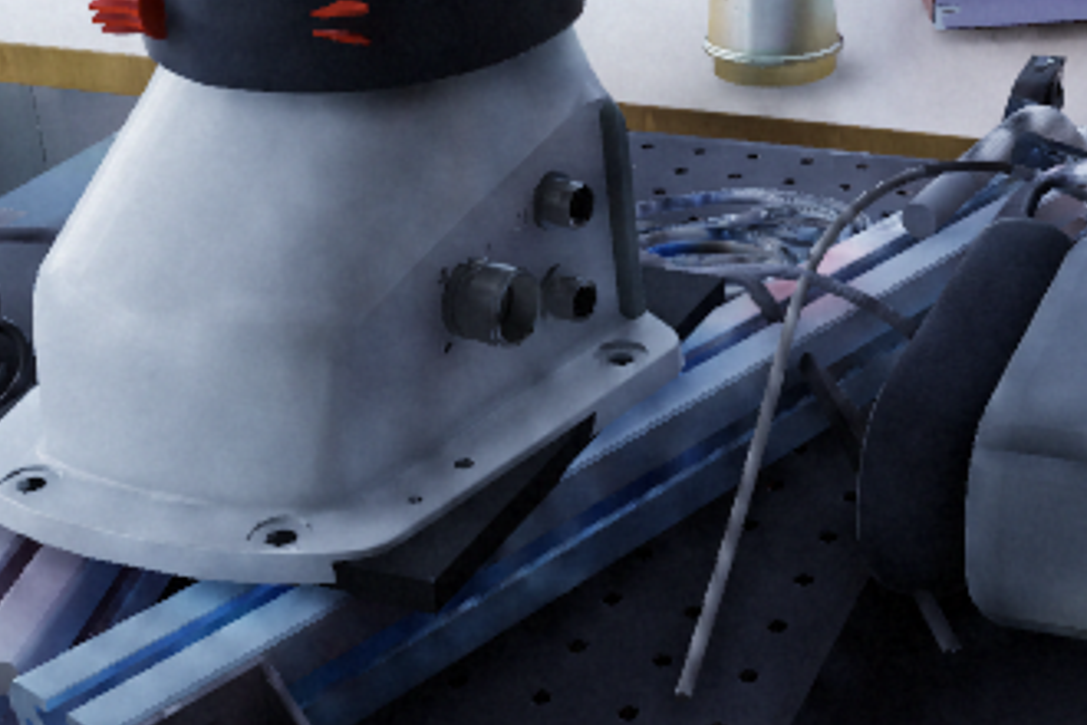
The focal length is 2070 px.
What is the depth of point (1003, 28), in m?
1.149
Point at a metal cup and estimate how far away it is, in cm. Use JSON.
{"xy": [755, 24], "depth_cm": 104.8}
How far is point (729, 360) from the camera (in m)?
0.650
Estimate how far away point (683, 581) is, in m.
0.610
